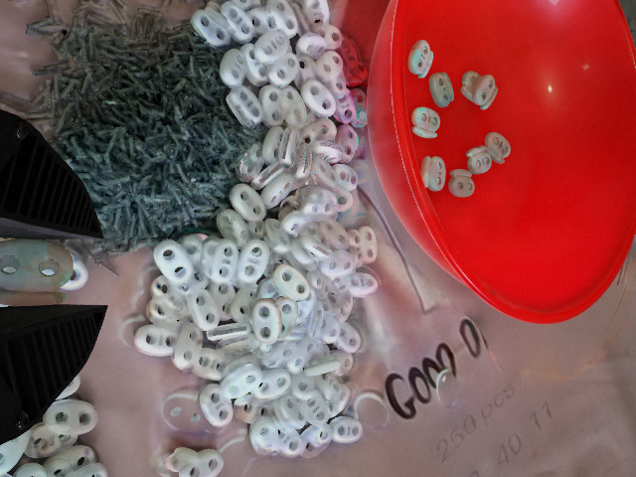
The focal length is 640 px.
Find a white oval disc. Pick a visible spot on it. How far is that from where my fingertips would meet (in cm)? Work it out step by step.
Where the fingertips would meet: at (59, 271), depth ≈ 18.2 cm
White oval disc: at (258, 331), depth ≈ 32.0 cm
Forward = object depth - fingertip depth = 32.0 - 18.2 = 13.8 cm
Right of the fingertips ≈ 4.4 cm
Down from the fingertips ≈ 3.7 cm
Total distance = √(forward² + right² + down²) = √(13.8² + 4.4² + 3.7²) = 14.9 cm
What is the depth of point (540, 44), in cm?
47.1
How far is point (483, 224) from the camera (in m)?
0.453
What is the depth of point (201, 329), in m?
0.319
